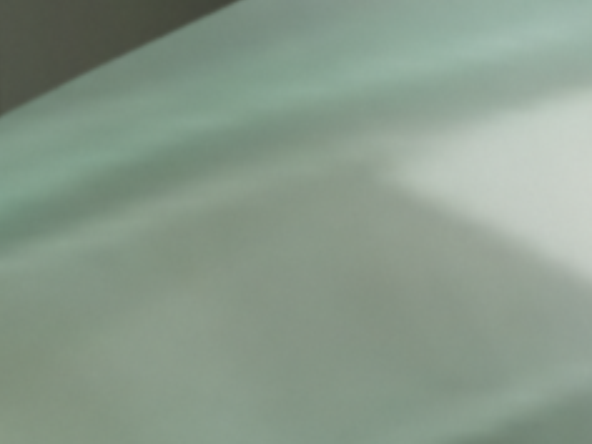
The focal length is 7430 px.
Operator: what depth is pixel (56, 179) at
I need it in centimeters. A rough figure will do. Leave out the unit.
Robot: 32
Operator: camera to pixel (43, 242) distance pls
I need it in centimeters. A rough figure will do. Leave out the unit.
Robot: 31
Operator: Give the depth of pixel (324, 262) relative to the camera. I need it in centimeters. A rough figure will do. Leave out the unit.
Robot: 31
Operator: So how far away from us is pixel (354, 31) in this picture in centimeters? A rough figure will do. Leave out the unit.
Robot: 33
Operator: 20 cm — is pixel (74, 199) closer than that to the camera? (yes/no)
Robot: No.
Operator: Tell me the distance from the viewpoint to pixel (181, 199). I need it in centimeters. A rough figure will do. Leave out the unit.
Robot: 32
